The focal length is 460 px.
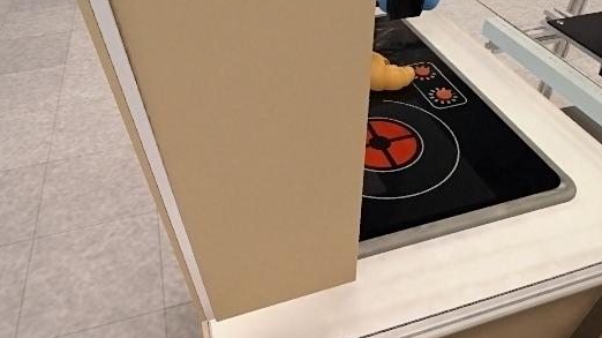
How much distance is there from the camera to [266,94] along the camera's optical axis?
0.486ft

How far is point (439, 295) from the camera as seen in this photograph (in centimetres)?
22.8

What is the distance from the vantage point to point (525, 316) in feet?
0.98

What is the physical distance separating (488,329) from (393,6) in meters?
0.23

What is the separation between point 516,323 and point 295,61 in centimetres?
25.8

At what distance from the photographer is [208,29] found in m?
0.13

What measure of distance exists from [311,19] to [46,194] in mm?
1354

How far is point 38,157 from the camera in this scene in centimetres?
140.6

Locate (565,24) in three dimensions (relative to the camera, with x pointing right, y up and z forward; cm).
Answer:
(30.6, 16.7, 52.3)

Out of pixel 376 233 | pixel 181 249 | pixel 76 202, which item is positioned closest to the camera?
pixel 181 249

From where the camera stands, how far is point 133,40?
0.423ft

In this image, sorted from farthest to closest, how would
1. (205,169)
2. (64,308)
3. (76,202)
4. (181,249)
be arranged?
(76,202) > (64,308) > (181,249) > (205,169)

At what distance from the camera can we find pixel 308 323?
8.69 inches

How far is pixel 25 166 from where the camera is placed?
54.18 inches

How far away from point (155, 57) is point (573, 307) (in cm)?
32.3

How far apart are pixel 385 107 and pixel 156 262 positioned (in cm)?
89.5

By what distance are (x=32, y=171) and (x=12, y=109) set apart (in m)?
0.39

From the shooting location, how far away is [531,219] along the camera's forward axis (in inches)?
10.33

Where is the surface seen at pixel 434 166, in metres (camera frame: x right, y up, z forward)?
(0.087, 0.001, 0.294)

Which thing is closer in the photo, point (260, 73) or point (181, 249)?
point (260, 73)

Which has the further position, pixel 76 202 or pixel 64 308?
pixel 76 202

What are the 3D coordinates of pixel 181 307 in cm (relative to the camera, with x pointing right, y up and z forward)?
(-26.1, -30.3, 99.9)
